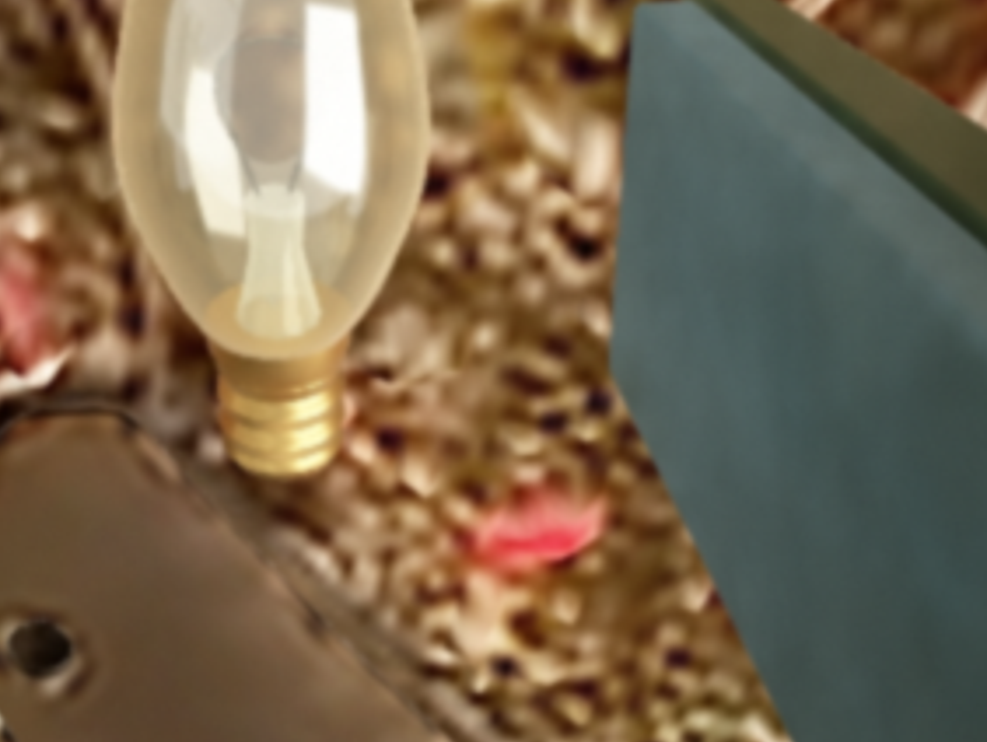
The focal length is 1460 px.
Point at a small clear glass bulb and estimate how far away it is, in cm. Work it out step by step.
Position in the image: (250, 103)
Endpoints: (116, 157), (430, 157)
Span in pixels = 430 - 116 = 314 px
Physical span ≈ 2.0 cm
Distance = focal length * physical span / span in pixels = 1460 * 2.0 / 314 = 9.3 cm
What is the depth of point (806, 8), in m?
0.105
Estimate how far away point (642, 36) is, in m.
0.077
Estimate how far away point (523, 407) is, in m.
0.117
